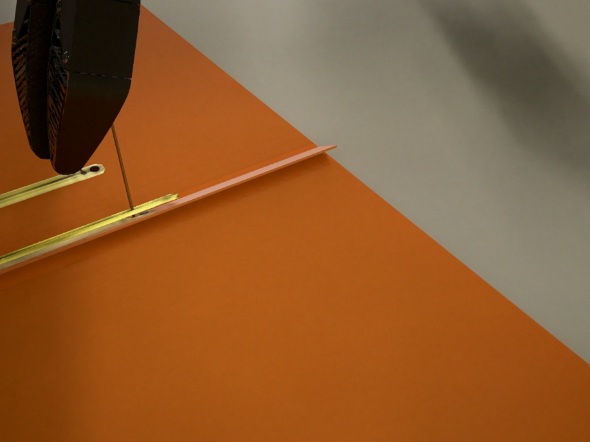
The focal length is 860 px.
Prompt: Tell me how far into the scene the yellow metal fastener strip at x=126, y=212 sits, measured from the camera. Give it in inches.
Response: 17.5

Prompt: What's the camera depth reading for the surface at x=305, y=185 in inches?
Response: 19.3

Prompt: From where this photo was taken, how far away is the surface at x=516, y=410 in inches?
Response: 14.6

